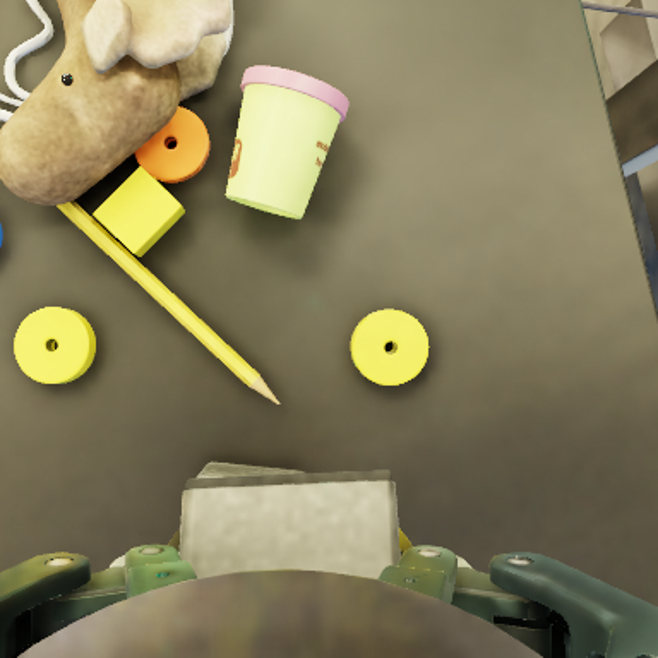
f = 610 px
Determine the physical width of the yellow-green container seen at (266, 144).
The yellow-green container seen at (266, 144): about 1.6 inches.
Determine the physical width of the yellow disc seen at (381, 364).
The yellow disc seen at (381, 364): about 1.4 inches.
Determine the physical width of the yellow block.
The yellow block: about 1.2 inches.
